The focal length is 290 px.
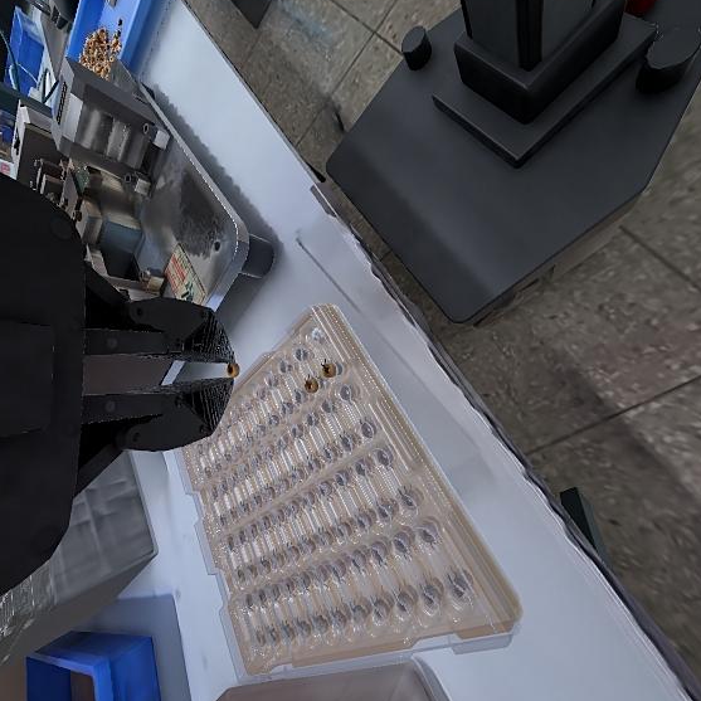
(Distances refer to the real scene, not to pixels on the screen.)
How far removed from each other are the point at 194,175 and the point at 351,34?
4.480 feet

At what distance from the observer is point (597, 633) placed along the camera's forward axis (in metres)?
0.137

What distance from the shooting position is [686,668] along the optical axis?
0.424 feet

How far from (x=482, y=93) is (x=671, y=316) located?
1.949ft

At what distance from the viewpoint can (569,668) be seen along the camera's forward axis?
142 mm

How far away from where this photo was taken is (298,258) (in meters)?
0.232

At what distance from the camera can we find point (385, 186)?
67.3 centimetres

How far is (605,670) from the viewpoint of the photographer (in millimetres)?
136

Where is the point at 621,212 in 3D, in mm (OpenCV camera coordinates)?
(433, -228, 492)

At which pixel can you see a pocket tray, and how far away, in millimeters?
[337,534], 189 millimeters

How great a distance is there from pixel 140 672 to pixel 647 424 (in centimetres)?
95.6

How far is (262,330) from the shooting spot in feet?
0.832

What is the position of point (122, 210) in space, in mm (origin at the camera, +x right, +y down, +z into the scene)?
(-252, -155, 293)

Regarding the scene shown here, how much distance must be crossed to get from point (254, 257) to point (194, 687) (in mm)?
436

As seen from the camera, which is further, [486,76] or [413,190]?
[413,190]

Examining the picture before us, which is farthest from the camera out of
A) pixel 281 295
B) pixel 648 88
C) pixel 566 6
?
pixel 648 88

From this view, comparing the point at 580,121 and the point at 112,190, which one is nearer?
the point at 112,190

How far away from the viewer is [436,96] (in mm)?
586
